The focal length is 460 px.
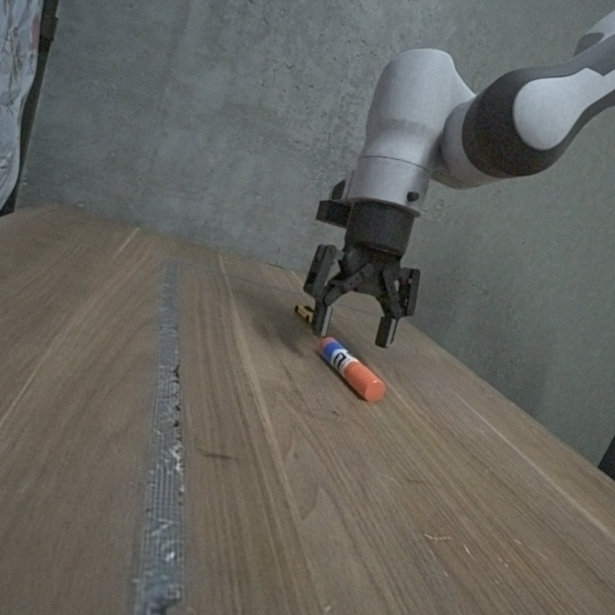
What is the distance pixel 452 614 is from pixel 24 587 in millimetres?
203

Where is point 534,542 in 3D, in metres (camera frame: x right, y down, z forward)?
(0.163, 0.168, 0.332)

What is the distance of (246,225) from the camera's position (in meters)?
1.034

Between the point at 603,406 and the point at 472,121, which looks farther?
the point at 603,406

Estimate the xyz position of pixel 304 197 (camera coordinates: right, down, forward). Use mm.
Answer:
(-7, -247, 1046)

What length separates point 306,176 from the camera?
1032mm

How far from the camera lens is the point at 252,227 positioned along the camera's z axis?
1039 millimetres

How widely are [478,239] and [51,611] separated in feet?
3.855

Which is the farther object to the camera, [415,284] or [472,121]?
[415,284]

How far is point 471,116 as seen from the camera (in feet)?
1.511

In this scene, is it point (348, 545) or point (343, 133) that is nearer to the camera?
point (348, 545)

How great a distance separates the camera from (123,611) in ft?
0.613

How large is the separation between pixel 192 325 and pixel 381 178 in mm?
265

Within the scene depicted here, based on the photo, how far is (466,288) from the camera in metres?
1.221

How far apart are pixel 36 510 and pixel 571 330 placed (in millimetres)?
1442

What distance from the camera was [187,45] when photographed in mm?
900

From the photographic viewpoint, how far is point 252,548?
0.241 m
